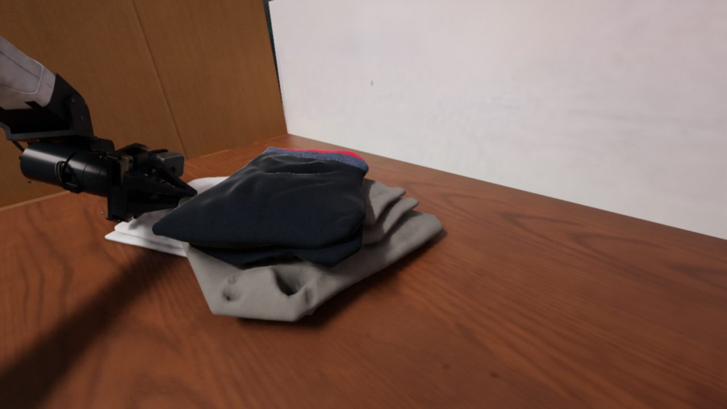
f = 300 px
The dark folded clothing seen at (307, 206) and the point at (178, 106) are 64.1 cm apart.
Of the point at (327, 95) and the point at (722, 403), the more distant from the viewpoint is the point at (327, 95).
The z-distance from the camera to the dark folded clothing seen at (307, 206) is 30.2 cm.
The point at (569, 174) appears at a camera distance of 49.2 cm.
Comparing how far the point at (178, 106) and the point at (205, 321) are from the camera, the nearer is the point at (205, 321).
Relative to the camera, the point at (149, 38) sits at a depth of 67.2 cm.
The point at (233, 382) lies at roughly 25.1 cm from the camera.
